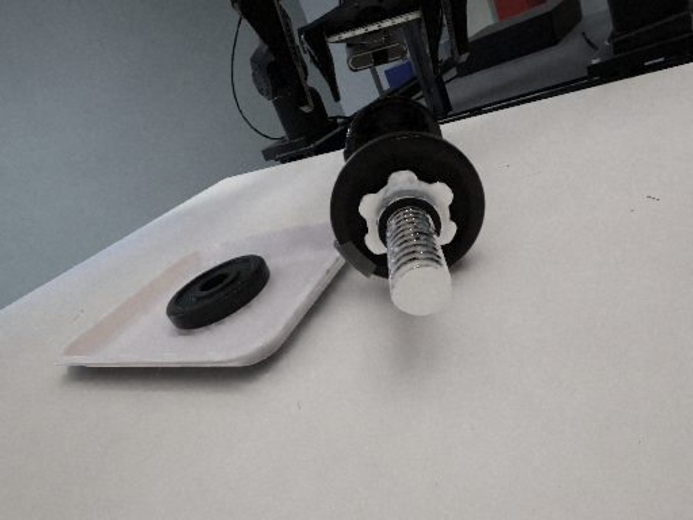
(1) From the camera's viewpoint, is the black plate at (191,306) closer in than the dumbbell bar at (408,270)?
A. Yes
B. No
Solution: B
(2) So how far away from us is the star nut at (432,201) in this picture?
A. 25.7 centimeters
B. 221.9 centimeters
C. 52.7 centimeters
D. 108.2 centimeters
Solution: A
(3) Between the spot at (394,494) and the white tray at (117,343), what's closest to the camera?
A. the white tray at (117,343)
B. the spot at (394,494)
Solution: B
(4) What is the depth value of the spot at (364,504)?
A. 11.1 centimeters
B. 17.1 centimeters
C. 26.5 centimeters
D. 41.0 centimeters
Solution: B
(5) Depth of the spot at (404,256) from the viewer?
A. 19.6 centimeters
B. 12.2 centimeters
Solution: A
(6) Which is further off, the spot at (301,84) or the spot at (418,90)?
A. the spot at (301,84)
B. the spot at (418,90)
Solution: B
